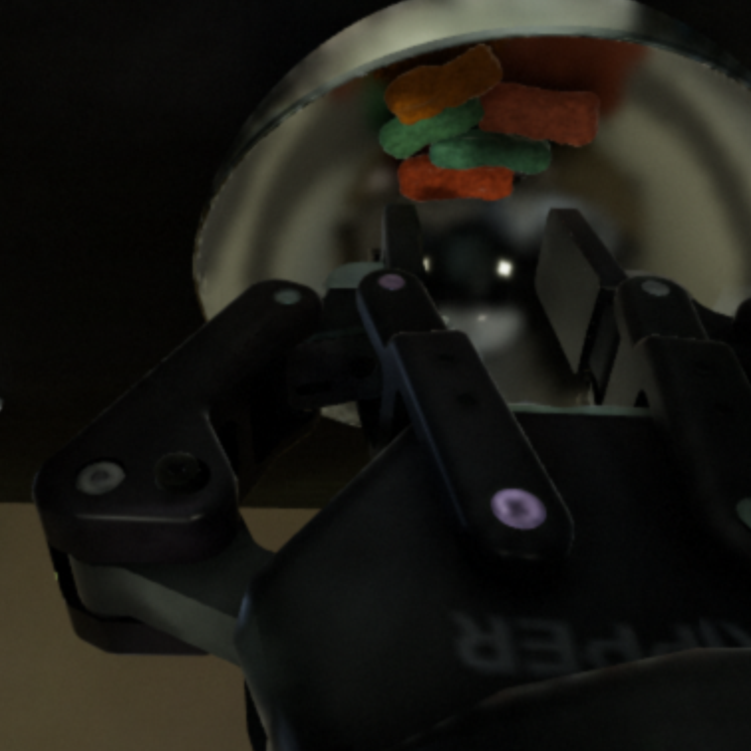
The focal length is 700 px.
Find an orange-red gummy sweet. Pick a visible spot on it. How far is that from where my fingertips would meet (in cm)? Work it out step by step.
Where the fingertips would meet: at (474, 241), depth ≈ 16.9 cm
Orange-red gummy sweet: at (477, 183), depth ≈ 18.9 cm
Forward = object depth - fingertip depth = 18.9 - 16.9 = 2.0 cm
Right of the fingertips ≈ 0.6 cm
Down from the fingertips ≈ -1.8 cm
Distance = √(forward² + right² + down²) = √(2.0² + 0.6² + (-1.8)²) = 2.8 cm
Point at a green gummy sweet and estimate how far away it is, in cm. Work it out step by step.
Location: (406, 140)
Edge pixels: (381, 146), (480, 102)
Size in pixels = √((480 - 381)² + (146 - 102)²) = 108 px
True size ≈ 2.7 cm
Distance = focal length × true size / size in pixels = 700 × 2.7 / 108 = 17.5 cm
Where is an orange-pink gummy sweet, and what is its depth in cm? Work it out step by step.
Location: (505, 114)
Edge pixels: (483, 108), (597, 120)
Size in pixels = √((597 - 483)² + (120 - 108)²) = 115 px
True size ≈ 2.7 cm
Distance = focal length × true size / size in pixels = 700 × 2.7 / 115 = 16.4 cm
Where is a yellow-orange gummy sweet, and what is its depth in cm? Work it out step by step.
Location: (404, 92)
Edge pixels: (387, 107), (498, 60)
Size in pixels = √((498 - 387)² + (107 - 60)²) = 121 px
True size ≈ 2.7 cm
Distance = focal length × true size / size in pixels = 700 × 2.7 / 121 = 15.6 cm
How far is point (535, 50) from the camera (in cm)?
16.0
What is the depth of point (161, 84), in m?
0.18
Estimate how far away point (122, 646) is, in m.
0.09
